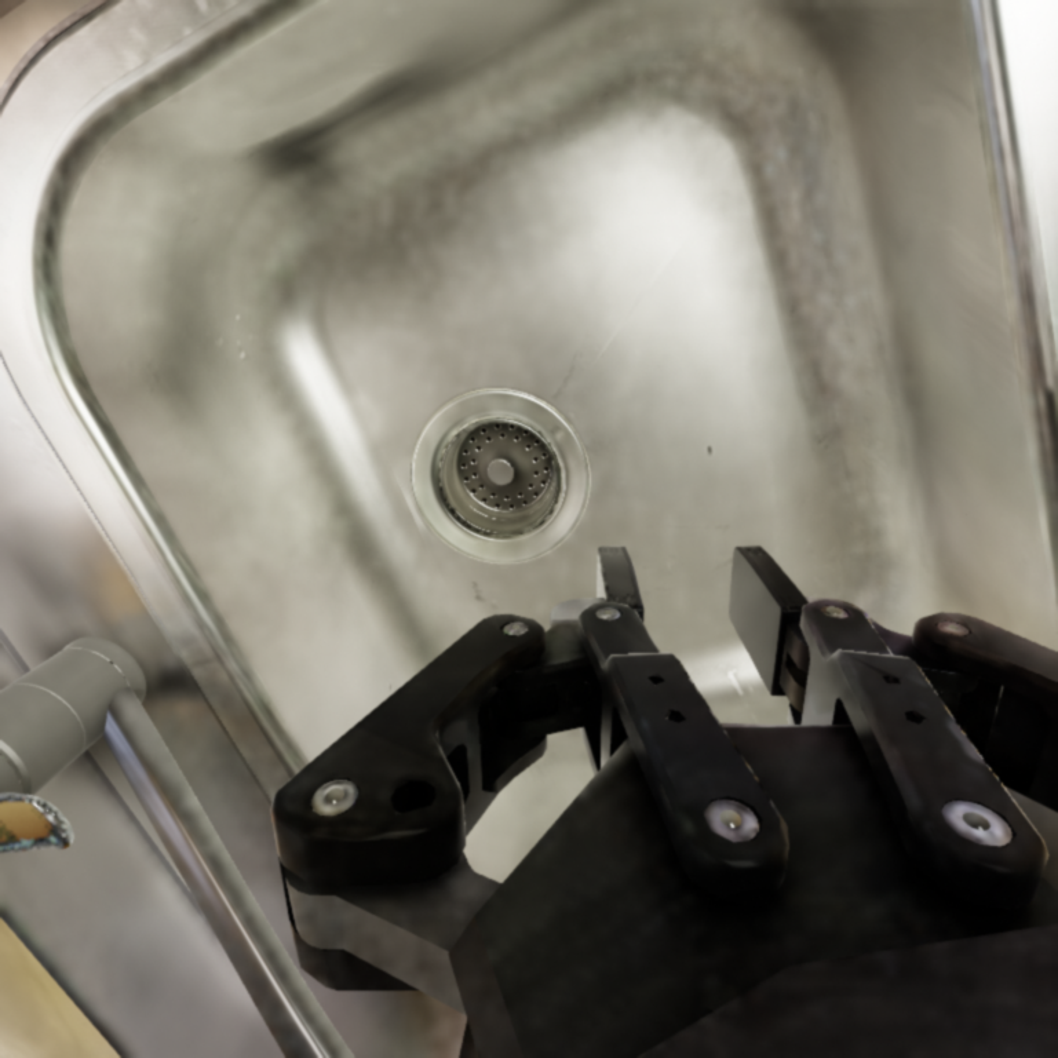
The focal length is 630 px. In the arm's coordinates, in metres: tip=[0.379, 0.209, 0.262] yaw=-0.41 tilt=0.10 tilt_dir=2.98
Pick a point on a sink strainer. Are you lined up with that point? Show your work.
Sink strainer: at (507, 475)
Going straight down, the gripper lands at: (646, 416)
Gap right in the image ≈ -0.089 m
Gap up in the image ≈ -0.042 m
Image right, in the arm's axes = (cos(yaw), sin(yaw)) = (cos(-0.41), sin(-0.41)) = (0.917, -0.399)
Image up, in the arm's axes = (-sin(yaw), cos(yaw)) = (0.399, 0.917)
Move = gap right * image right + gap up * image up = -0.089 * (0.917, -0.399) + (-0.042) * (0.399, 0.917) = (-0.098, -0.003) m
Goal = tip + move = (0.379, 0.209) + (-0.098, -0.003) = (0.281, 0.206) m
Length of the move = sqrt((-0.098)^2 + (-0.003)^2) = 0.098 m
Lined up (within 0.02 m)? 0.098 >= 0.02, so no
